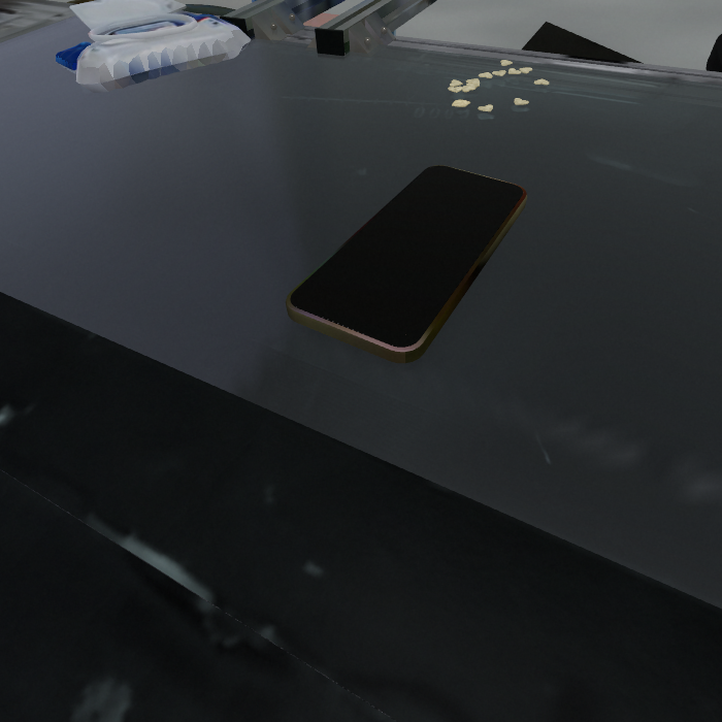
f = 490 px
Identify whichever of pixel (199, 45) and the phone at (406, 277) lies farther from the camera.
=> Pixel (199, 45).
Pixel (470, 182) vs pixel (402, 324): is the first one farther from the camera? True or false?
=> True.
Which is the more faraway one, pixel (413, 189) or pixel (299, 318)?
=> Pixel (413, 189).
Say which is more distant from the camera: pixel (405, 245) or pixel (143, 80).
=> Pixel (143, 80).
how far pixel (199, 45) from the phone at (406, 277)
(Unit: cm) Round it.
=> 39 cm.
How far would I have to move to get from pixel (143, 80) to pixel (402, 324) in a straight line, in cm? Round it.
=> 41 cm.
